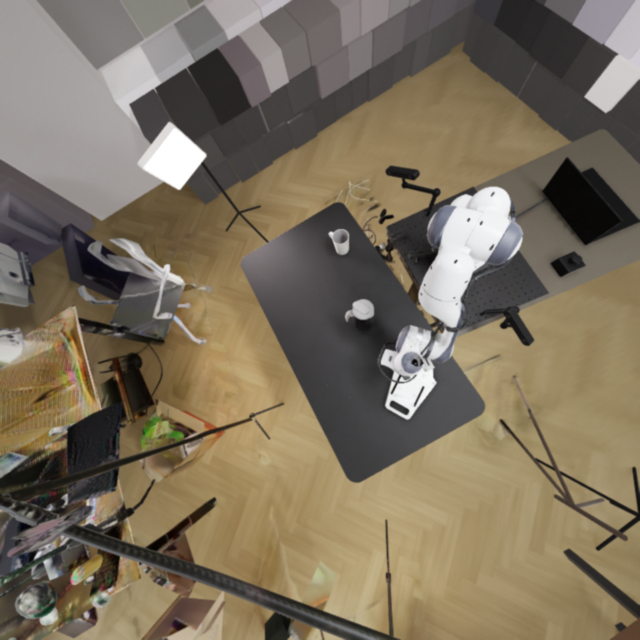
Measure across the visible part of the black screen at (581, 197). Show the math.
Real span ~ 39.9 cm
Edges: (557, 170), (613, 233)
Span in pixels = sqrt((613 - 557)**2 + (233 - 170)**2) = 84 px
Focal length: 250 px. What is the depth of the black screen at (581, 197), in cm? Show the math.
Distance = focal length * real span / span in pixels = 250 * 39.9 / 84 = 118.8 cm
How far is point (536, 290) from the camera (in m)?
1.175
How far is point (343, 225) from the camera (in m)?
1.411
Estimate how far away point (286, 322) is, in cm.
133.6
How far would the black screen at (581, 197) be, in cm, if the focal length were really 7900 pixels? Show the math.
Distance = focal length * real span / span in pixels = 7900 * 39.9 / 84 = 3752.5 cm
